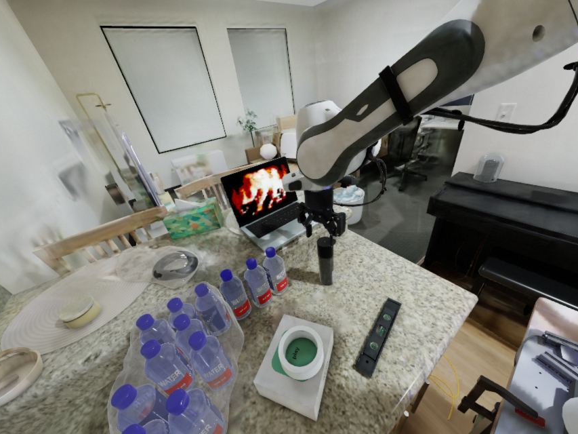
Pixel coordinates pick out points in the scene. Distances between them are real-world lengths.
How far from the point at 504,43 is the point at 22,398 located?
3.132 ft

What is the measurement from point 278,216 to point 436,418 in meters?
1.246

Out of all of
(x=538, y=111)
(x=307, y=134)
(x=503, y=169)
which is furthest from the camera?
(x=503, y=169)

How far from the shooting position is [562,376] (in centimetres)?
43.0

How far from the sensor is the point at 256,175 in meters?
0.859

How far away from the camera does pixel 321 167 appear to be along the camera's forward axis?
0.317m

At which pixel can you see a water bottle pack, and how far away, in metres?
[184, 383], 0.355 metres

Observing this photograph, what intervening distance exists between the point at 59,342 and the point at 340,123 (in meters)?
0.819

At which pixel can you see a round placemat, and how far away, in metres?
[35, 325], 0.594 metres

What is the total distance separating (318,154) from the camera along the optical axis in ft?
1.020

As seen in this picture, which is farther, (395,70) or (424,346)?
(424,346)

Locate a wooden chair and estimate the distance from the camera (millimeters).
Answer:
[90, 237], 796 millimeters

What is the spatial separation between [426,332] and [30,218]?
1.784 metres

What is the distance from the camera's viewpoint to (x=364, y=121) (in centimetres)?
25.9

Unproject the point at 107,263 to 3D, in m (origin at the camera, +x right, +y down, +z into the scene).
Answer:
(-0.672, 0.171, 0.793)

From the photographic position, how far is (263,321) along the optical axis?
628 mm

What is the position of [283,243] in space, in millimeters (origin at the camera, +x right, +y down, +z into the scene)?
(-13, 89, 723)

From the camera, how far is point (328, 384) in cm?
46.9

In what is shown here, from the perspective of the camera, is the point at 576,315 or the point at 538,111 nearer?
the point at 576,315

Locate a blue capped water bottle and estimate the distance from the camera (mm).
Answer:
(277, 262), 635 mm

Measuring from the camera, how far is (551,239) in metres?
0.910
